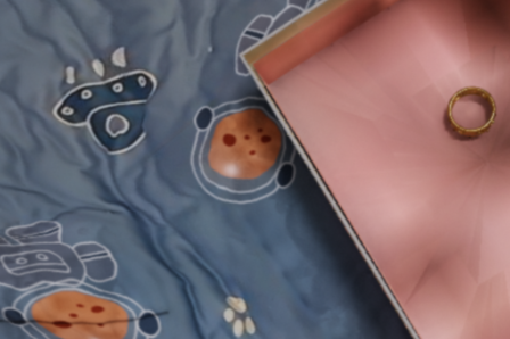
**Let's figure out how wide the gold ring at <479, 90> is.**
I'd put it at 23 mm.

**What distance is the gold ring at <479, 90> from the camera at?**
I'd estimate 447 mm.

